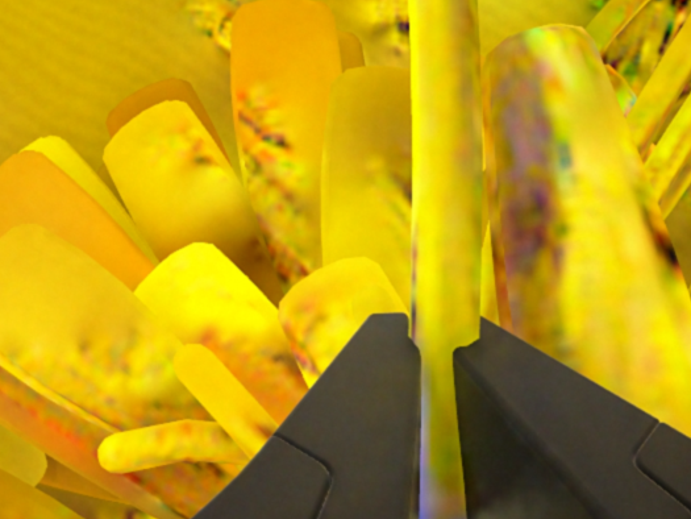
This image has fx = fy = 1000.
Input: Depth estimate for the surface at <673, 191>, please. Answer in a sentence.
Output: The z-distance from the camera to the surface at <673, 191> is 8.2 inches.
Input: What distance separates the surface at <532, 441> from the camera? Answer in a sentence.
Output: The z-distance from the camera to the surface at <532, 441> is 2.9 inches.
Input: Determine the additional camera distance of the surface at <87, 491> over the surface at <127, 365>. Answer in a sentence.
Output: The additional distance from the camera to the surface at <87, 491>, beyond the surface at <127, 365>, is 2.1 inches.
Input: What's the depth to the surface at <438, 391>? Answer in a sentence.
Output: The surface at <438, 391> lies at roughly 3.7 inches from the camera.
Input: Depth of the surface at <300, 210> from the viewer? Answer in a sentence.
Output: The camera sees the surface at <300, 210> at a depth of 9.3 inches.
